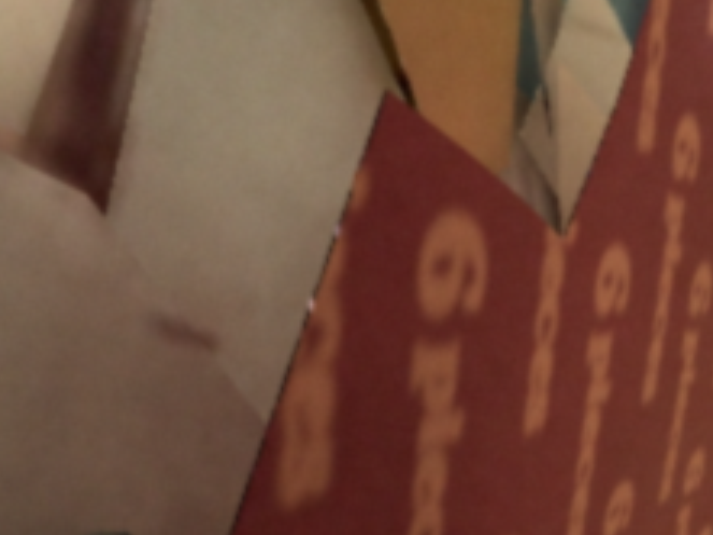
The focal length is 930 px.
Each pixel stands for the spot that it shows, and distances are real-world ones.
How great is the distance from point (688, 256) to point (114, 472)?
0.419 feet

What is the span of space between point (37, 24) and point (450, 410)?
0.315 ft

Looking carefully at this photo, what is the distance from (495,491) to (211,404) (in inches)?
2.21

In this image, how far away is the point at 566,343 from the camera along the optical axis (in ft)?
0.493

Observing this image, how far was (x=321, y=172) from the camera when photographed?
0.201 m

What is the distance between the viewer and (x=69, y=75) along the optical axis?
0.173 m

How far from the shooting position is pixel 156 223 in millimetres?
161

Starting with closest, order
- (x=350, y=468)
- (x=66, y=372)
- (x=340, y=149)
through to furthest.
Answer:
(x=350, y=468)
(x=66, y=372)
(x=340, y=149)

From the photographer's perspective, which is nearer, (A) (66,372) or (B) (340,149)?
(A) (66,372)

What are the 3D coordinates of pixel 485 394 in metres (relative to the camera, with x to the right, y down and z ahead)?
(0.018, 0.018, 0.127)

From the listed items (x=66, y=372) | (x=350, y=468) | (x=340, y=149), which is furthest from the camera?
(x=340, y=149)

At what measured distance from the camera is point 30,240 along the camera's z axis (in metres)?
0.135

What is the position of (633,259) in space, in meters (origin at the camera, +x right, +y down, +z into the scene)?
(0.051, -0.001, 0.172)

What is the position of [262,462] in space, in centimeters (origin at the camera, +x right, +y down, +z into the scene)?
(-0.9, 1.8, 8.7)

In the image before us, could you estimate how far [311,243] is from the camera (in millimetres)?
197

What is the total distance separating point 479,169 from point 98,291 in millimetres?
64

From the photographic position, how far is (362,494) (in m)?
0.103

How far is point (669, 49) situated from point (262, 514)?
0.124m

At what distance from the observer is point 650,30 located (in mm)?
163

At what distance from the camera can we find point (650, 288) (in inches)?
7.20

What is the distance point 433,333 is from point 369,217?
0.84 inches
